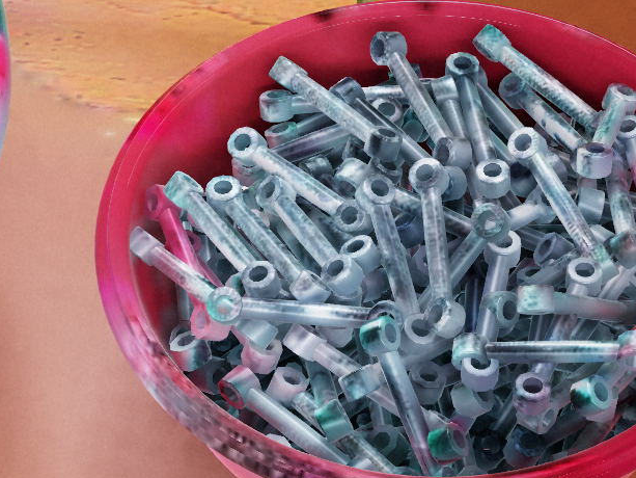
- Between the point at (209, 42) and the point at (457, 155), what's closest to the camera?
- The point at (457, 155)
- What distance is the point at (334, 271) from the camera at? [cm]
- Roughly 75.7 cm
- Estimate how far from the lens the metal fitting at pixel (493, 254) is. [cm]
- Roughly 76.7 cm
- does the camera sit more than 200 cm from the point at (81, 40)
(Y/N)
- N
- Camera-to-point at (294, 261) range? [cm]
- Roughly 76.1 cm
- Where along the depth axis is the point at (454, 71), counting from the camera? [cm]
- Roughly 81.6 cm
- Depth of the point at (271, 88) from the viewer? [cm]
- Roughly 83.5 cm
